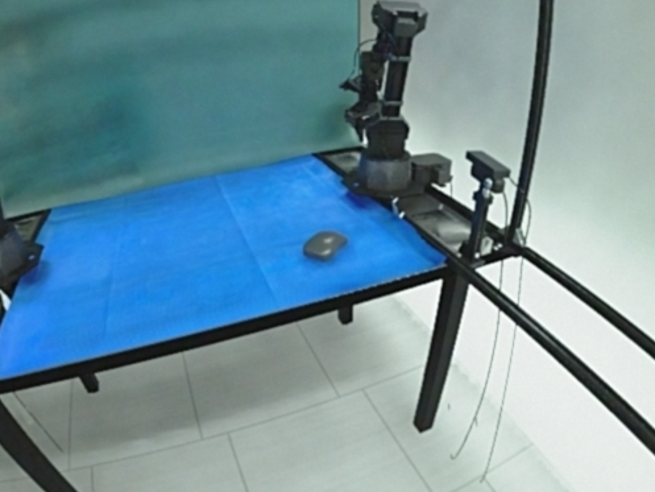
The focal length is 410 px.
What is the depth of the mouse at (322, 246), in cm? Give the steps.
True span ≈ 8.5 cm
Edges: (303, 246), (345, 246)
Span in pixels = 345 − 303 = 42 px
Distance from the camera = focal length × true span ÷ span in pixels = 410 × 8.5 ÷ 42 = 83.0 cm
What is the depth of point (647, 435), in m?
0.39
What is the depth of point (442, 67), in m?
1.18
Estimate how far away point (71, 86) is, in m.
0.91
